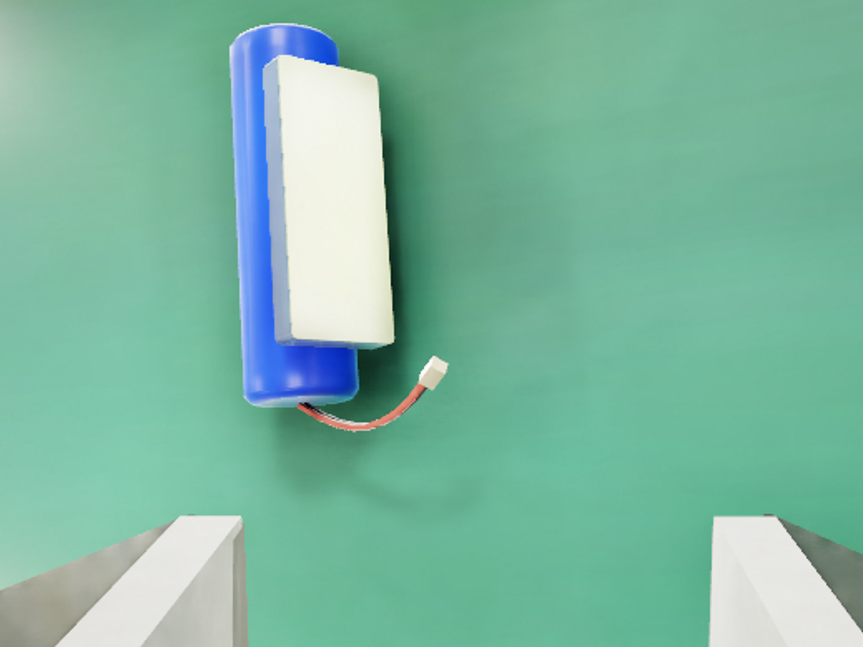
how much up/down does the arm need to go, in the gripper's frame, to face the blue battery pack straight on
1.9 inches up
Is the closest approach of the TCP's axis to the spot at x=172, y=303 within 1 inch? (Y/N)
N
How far ahead of your fingertips is the blue battery pack, counting only the way the gripper faces?
3.4 inches
please estimate depth for the spot at x=216, y=506
8.4 inches
How far must I translate sideways so my jaws align with the blue battery pack?
1.1 inches left
The spot at x=172, y=303: still ahead of the fingertips after they advance 2.2 inches in the direction they face? (Y/N)
Y
